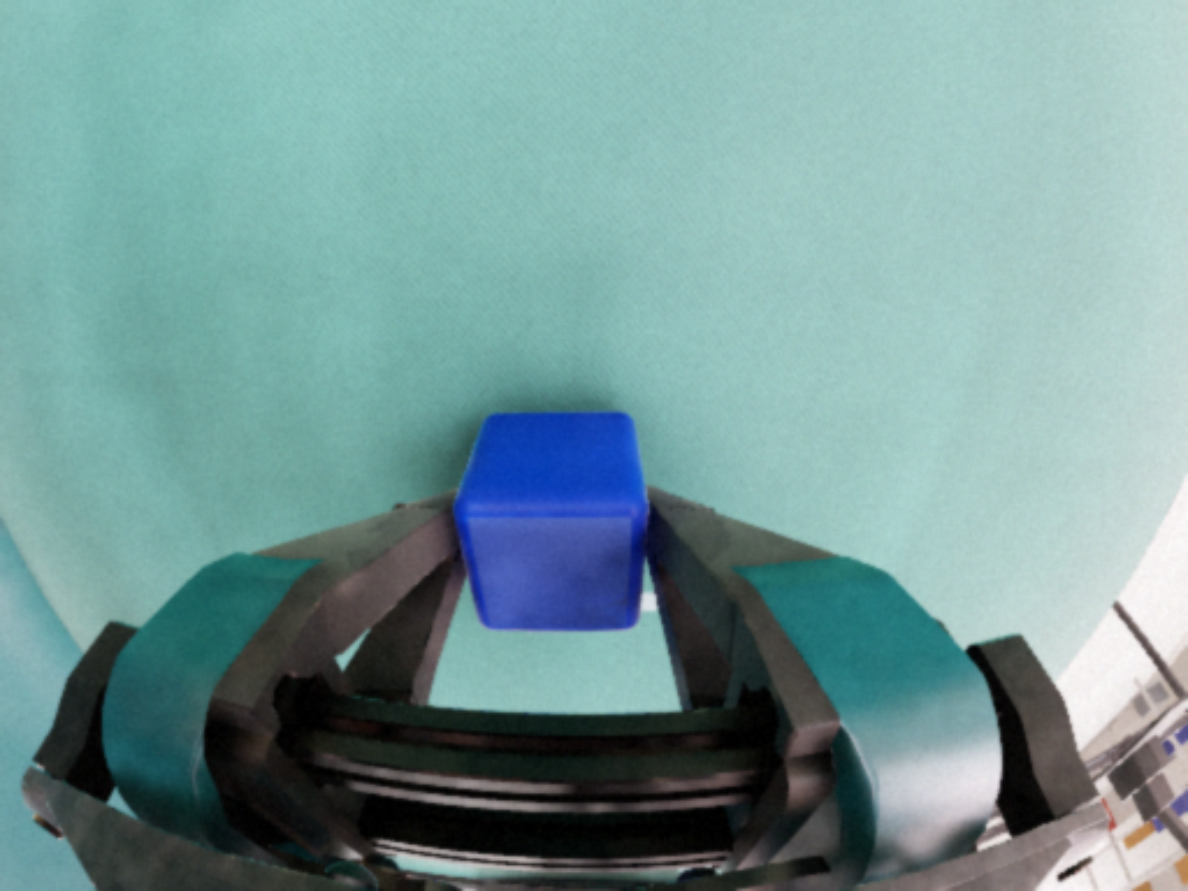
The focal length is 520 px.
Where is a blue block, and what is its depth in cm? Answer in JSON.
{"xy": [532, 525], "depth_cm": 10.0}
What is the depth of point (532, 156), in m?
0.104
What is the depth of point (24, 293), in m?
0.107
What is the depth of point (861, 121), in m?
0.097
